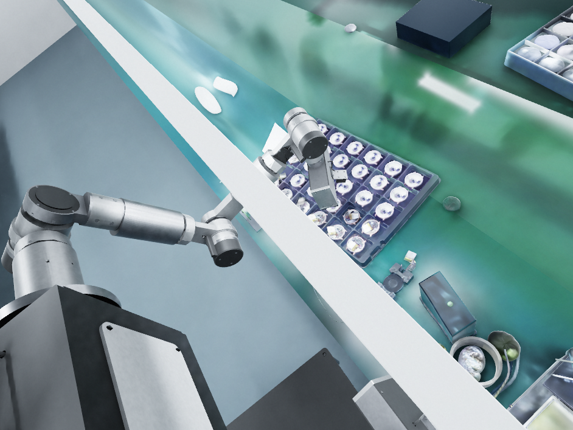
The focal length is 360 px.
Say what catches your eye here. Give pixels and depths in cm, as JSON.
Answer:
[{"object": "dark flat box", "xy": [448, 22], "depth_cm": 112.9}, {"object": "dark rectangular box", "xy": [456, 323], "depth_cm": 67.6}, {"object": "dark tray", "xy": [410, 206], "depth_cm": 91.6}]

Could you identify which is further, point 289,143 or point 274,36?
point 274,36

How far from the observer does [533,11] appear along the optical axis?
1111 millimetres

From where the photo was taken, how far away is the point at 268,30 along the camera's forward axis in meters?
1.58

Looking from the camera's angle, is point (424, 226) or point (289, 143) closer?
point (289, 143)

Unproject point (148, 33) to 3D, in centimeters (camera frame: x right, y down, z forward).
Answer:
(-75.9, -99.7, 200.1)

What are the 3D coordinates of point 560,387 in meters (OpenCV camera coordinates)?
(0.438, 0.276, 0.588)

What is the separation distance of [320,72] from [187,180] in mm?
1396

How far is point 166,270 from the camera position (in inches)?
83.20

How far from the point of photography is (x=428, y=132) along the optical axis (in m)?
1.03

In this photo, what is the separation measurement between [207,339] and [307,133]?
1444 mm

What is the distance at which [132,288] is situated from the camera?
7.021 ft

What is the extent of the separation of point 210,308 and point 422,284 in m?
1.37

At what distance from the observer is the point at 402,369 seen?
255mm

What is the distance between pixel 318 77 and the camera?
1.31 meters

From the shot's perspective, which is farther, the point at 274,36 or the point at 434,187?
the point at 274,36

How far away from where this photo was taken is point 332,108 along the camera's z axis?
121.3 cm

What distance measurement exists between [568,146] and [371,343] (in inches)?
34.90
